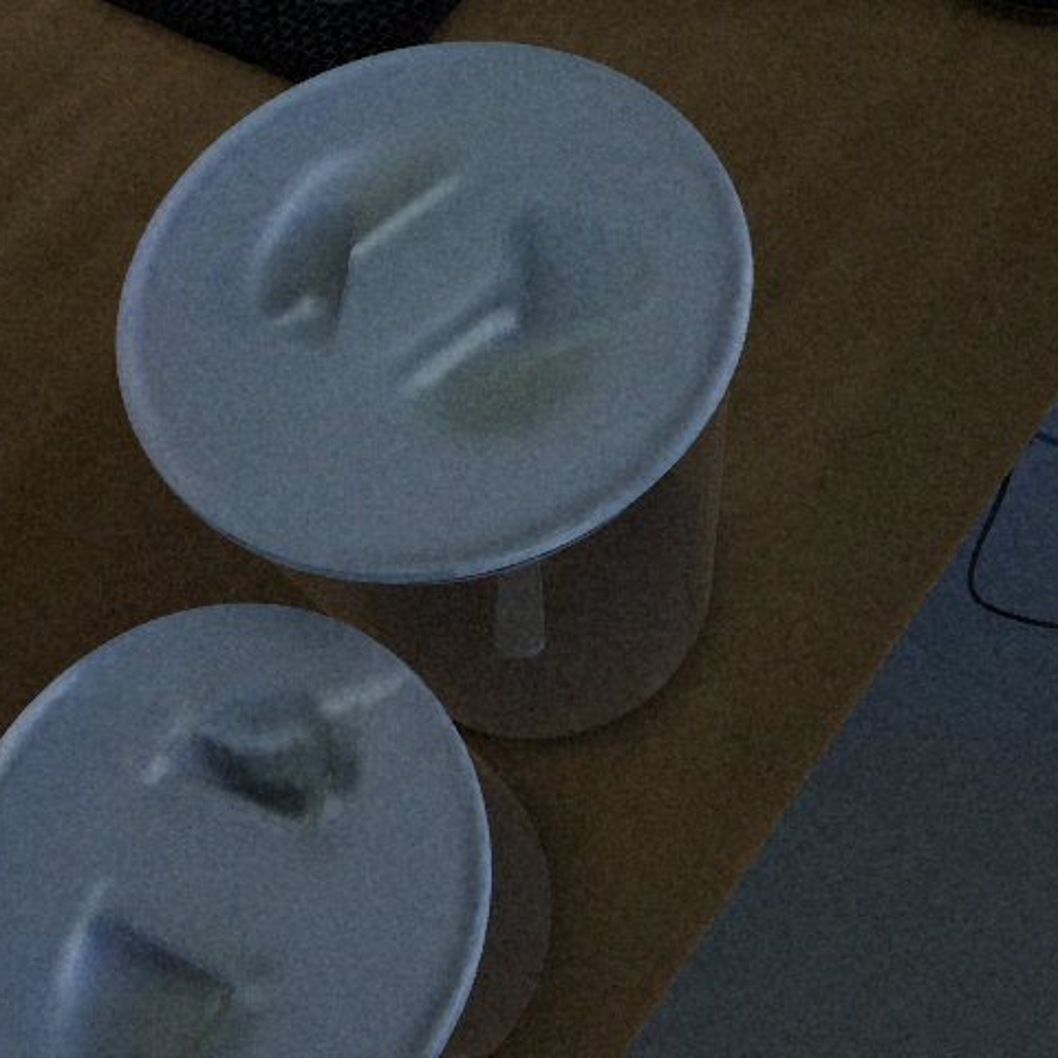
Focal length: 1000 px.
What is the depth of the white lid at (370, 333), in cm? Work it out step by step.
Actual size ≈ 12.1 cm
Edge pixels: (128, 415), (742, 210)
Size in pixels = √((742 - 128)² + (415 - 210)²) = 647 px
Depth = focal length × actual size / size in pixels = 1000 × 12.1 / 647 = 18.7 cm
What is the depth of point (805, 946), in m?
1.020
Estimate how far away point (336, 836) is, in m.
0.187
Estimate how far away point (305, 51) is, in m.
0.449
